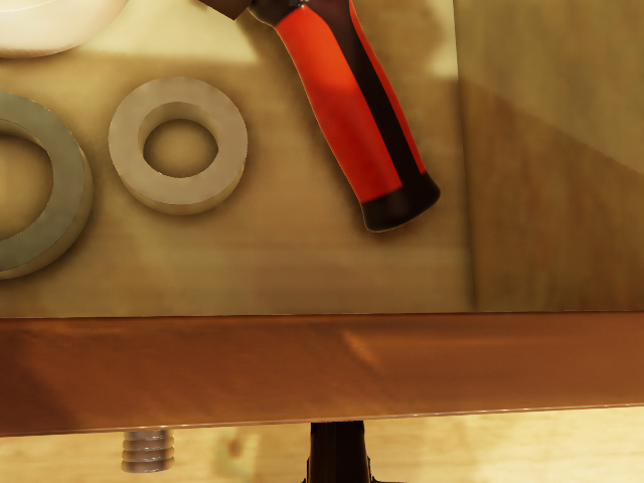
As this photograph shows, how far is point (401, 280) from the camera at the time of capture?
0.910 ft

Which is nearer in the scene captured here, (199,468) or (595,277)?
(595,277)

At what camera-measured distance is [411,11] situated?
30.5 centimetres

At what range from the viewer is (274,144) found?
278 mm

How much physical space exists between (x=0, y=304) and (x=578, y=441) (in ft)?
3.67

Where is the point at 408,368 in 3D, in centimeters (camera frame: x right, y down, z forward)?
(1.3, 2.0, 9.0)

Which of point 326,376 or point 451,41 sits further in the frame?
point 451,41

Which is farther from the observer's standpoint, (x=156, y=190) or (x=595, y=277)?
(x=156, y=190)

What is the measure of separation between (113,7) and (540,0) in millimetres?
184

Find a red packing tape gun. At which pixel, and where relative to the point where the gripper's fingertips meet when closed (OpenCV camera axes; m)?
[381, 171], offset (0.022, -0.074, 0.112)

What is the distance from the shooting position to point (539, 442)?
109.5 cm

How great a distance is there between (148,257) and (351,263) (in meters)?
0.09

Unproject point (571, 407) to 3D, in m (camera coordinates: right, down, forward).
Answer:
(0.040, 0.027, 0.094)

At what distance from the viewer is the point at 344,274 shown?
0.895ft

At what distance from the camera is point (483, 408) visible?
92 mm

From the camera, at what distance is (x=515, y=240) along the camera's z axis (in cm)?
24.4

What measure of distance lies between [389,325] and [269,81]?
0.22 metres

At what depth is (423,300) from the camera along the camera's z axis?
0.28m
